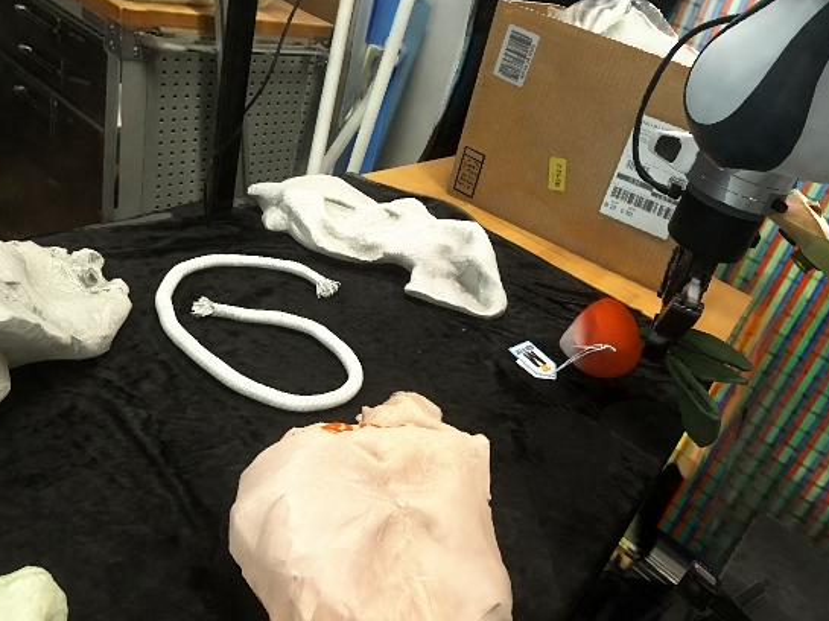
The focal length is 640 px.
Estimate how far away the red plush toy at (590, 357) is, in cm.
61.9
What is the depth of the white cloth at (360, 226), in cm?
80.1
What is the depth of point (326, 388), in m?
0.57
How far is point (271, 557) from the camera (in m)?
0.34
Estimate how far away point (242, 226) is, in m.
0.75
